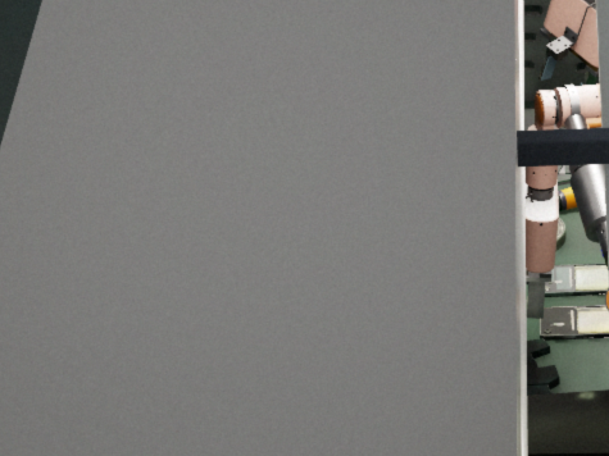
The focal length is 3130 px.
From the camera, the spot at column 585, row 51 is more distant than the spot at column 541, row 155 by one hundred fifty-three centimetres.
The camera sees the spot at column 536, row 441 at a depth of three hundred ninety-seven centimetres.
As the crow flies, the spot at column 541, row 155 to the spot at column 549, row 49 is one hundred fifty-seven centimetres.
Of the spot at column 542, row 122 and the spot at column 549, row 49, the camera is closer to the spot at column 542, row 122.
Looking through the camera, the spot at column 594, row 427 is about three hundred ninety-nine centimetres away.
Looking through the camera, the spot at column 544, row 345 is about four hundred forty-two centimetres away.
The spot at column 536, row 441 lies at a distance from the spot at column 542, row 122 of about forty-seven centimetres.
